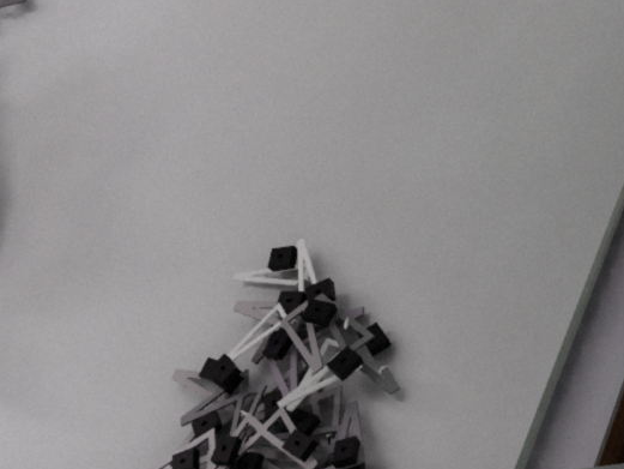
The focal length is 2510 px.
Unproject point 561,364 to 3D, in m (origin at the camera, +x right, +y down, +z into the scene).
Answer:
(0.055, 0.028, 0.553)

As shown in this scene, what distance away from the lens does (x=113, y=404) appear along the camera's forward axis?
2.052 ft

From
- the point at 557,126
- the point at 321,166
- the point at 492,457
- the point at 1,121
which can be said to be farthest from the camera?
the point at 1,121

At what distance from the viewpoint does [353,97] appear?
630mm

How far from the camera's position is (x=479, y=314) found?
1.869 ft

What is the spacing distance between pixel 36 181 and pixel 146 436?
10.5cm

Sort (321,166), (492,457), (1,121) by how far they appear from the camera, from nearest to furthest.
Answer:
(492,457) < (321,166) < (1,121)

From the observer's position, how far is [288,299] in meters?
0.598

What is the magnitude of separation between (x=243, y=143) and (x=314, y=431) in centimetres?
10.0

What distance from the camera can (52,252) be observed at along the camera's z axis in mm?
669

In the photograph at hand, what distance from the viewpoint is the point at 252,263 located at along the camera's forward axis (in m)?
0.621

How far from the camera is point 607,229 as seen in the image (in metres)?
0.562

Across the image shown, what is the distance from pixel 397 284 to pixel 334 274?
0.066 feet

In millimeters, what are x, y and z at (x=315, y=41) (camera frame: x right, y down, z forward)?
(1, -50, 650)

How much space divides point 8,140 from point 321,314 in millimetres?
156

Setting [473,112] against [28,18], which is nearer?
[473,112]

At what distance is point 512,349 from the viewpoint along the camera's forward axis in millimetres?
560

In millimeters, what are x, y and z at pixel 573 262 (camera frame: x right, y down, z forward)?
(59, 6, 563)

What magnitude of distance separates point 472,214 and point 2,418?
142 millimetres

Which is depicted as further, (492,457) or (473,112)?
(473,112)

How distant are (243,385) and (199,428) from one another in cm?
1.5

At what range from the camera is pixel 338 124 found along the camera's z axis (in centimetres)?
62.8

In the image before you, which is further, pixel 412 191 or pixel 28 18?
pixel 28 18
